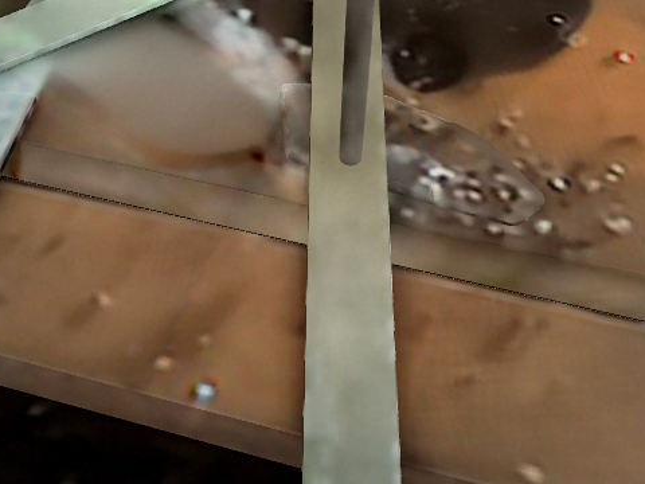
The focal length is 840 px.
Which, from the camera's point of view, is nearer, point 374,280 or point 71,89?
point 374,280

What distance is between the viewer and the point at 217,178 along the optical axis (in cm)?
22.3

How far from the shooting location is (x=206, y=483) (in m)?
0.191

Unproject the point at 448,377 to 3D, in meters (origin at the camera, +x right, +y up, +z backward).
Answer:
(0.028, -0.030, -0.188)

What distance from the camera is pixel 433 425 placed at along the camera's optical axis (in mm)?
181

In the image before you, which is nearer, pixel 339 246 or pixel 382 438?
pixel 382 438

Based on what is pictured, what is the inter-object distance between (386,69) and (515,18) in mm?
47

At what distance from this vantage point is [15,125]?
0.748 feet

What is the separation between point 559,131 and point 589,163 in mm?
13

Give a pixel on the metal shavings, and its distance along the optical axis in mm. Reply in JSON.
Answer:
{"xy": [453, 164], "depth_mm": 224}

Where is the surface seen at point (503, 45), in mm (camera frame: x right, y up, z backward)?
(54, 59, -256)

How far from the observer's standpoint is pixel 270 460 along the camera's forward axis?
19.5 centimetres

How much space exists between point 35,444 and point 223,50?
126mm

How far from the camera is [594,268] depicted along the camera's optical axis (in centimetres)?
20.9

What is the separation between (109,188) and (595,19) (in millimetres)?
156

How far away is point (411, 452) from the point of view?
17.8 cm

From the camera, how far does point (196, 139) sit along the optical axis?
0.231 meters
